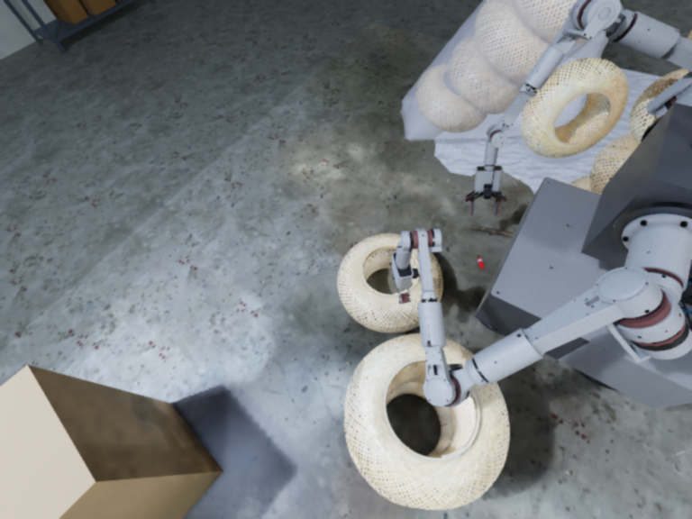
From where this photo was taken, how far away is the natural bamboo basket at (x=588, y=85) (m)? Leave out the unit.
1.46
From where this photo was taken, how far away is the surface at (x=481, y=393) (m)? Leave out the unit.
0.84
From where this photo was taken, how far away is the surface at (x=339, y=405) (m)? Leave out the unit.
1.24
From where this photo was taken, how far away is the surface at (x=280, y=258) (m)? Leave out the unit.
1.61
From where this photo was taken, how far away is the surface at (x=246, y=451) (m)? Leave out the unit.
1.19
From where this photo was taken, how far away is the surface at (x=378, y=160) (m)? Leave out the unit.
1.89
